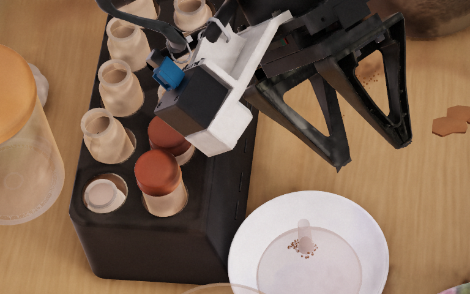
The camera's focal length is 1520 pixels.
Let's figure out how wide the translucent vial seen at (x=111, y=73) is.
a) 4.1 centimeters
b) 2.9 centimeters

b) 2.9 centimeters

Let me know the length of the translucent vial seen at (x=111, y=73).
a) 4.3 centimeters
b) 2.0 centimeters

a) 4.3 centimeters

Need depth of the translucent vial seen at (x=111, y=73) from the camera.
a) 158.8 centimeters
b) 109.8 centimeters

b) 109.8 centimeters

